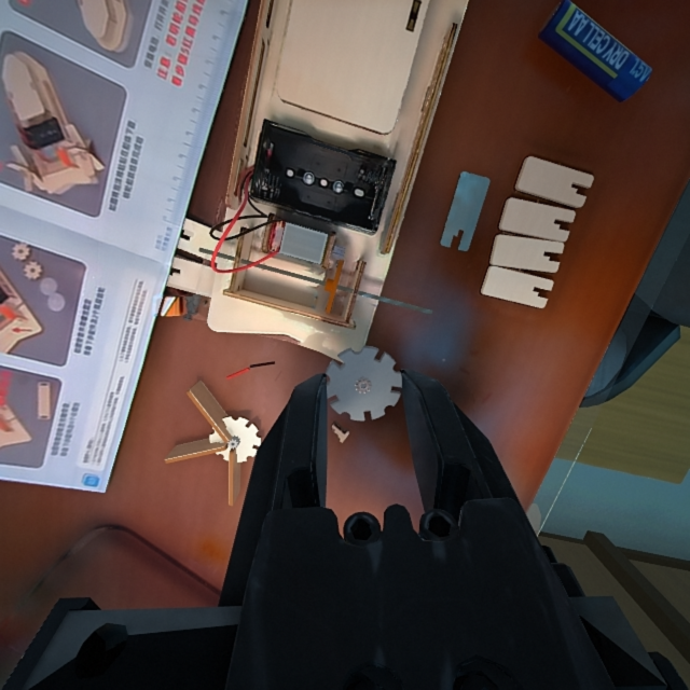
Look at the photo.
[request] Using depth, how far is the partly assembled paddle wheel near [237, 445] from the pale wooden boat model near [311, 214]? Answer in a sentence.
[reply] The distance is about 127 millimetres.
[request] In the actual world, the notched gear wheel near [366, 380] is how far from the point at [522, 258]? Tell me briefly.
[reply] About 113 millimetres apart.
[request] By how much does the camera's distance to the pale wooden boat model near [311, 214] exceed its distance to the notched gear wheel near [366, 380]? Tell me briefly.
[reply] 37 millimetres.
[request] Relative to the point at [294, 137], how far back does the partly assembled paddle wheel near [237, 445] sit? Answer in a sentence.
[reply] It's 32 millimetres farther away.
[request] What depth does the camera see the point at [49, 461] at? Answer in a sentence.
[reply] The camera is 183 millimetres from the point at [49, 461].
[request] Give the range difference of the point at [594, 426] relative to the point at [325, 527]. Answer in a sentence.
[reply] The point at [594, 426] is farther by 489 millimetres.
